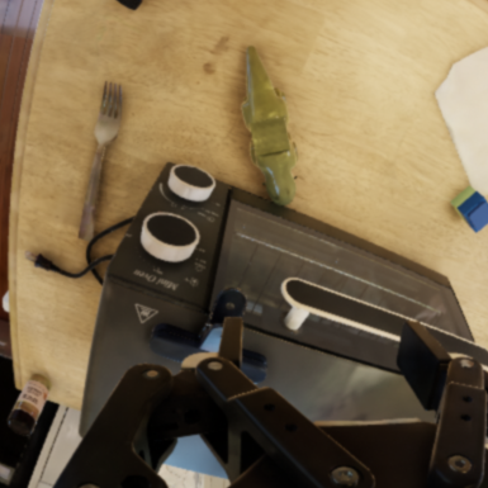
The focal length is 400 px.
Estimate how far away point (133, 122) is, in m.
0.388
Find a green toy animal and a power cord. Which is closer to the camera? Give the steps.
Green toy animal: pixel (268, 155), depth ≈ 35.4 cm
Power cord: pixel (47, 266), depth ≈ 46.1 cm
Compare the depths: 35.4 < 46.1
Closer to the camera: green toy animal
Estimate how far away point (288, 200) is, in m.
0.403
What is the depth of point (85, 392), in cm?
31.4
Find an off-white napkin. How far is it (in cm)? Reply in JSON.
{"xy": [487, 84], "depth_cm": 35.5}
